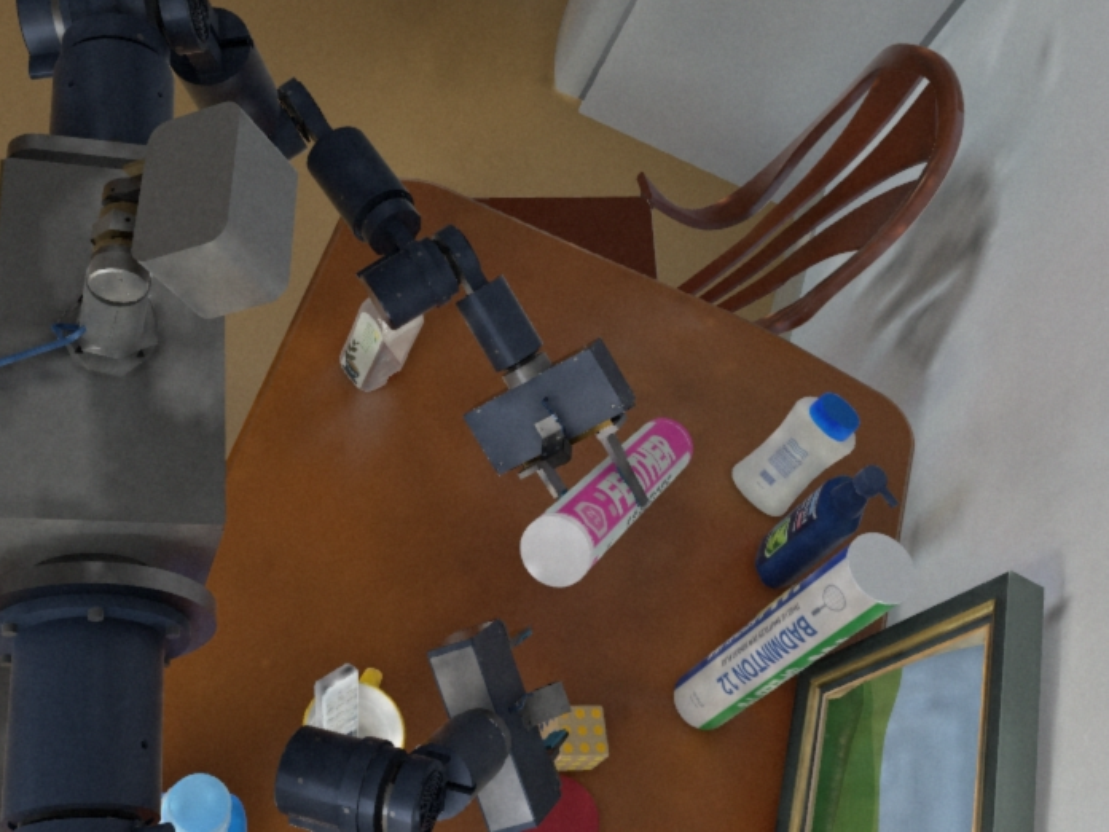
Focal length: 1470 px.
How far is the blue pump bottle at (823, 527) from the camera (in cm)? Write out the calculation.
Real span ~ 6.7 cm
Edge pixels: (803, 500), (837, 546)
Apparent span = sqrt((837 - 803)**2 + (546 - 500)**2) = 57 px
Distance from the camera = focal length * real span / apparent span = 1470 * 6.7 / 57 = 172.8 cm
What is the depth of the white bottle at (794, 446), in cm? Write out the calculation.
Real span ~ 7.2 cm
Edge pixels: (776, 428), (820, 473)
Apparent span = sqrt((820 - 776)**2 + (473 - 428)**2) = 63 px
Distance from the camera = focal length * real span / apparent span = 1470 * 7.2 / 63 = 168.0 cm
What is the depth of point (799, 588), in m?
1.41
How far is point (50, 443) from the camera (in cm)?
98.7
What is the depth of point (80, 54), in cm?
122.9
